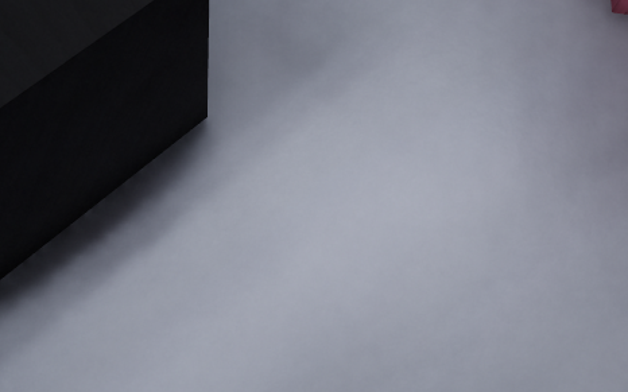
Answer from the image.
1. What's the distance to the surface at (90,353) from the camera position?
Somewhere near 18.0 cm.
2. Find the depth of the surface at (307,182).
Looks like 20.1 cm.
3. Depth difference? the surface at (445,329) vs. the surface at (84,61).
I'd say 3.5 cm.
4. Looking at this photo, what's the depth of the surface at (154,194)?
Somewhere near 19.6 cm.
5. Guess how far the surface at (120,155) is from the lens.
About 18.6 cm from the camera.
